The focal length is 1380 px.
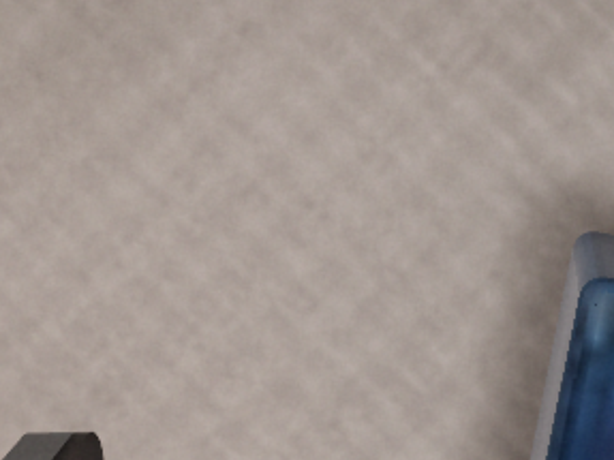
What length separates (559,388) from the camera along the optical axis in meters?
0.24

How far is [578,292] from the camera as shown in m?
0.24

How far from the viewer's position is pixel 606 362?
9.14 inches

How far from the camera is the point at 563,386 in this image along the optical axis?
23.6 cm

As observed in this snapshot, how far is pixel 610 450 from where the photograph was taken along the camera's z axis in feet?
0.77

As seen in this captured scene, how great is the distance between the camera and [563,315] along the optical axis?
25.7 centimetres
